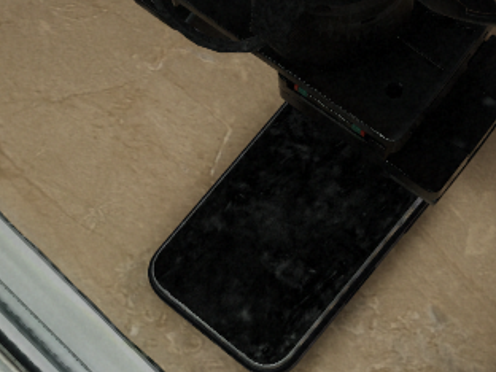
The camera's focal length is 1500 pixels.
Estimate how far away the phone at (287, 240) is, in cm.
64.3
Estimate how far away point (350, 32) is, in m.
0.489
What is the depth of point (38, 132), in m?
0.664
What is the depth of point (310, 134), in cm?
63.5
